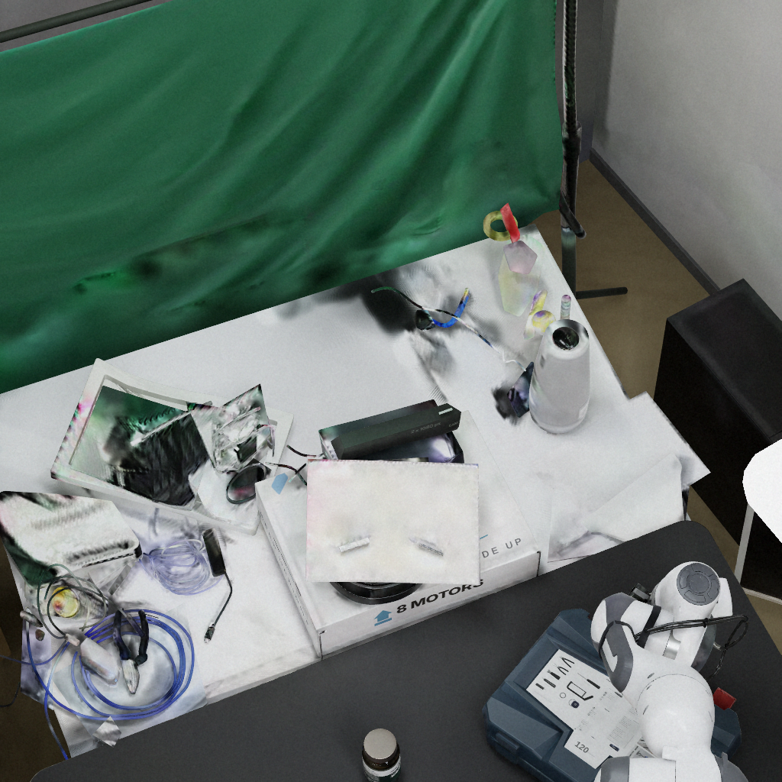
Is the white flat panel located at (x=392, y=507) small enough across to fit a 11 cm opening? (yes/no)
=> no
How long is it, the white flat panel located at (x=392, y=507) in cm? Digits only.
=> 30
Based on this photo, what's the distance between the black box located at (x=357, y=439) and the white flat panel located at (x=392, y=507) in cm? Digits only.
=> 13
